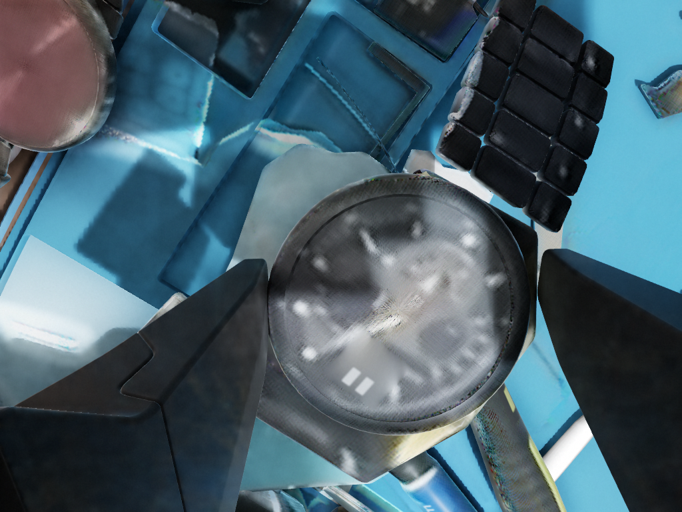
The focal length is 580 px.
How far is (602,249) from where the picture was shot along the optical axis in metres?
0.160

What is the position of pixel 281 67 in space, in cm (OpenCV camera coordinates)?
(-1.6, -5.0, 15.6)

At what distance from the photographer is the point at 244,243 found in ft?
0.545

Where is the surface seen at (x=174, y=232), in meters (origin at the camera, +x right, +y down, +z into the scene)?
(-0.048, -0.007, 0.166)

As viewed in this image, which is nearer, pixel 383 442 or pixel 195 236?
pixel 383 442

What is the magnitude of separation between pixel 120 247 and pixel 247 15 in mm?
73

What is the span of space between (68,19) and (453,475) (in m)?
0.160

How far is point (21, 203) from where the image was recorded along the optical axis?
170mm

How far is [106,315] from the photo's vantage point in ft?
0.574

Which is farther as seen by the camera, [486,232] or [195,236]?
[195,236]

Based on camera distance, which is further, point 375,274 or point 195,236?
point 195,236

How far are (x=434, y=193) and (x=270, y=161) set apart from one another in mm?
74

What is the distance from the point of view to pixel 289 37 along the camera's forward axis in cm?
15.4

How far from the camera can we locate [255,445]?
0.169 meters

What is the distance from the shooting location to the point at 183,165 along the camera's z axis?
0.531 feet

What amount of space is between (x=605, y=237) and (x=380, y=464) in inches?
3.58

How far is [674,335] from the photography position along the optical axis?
2.80 inches
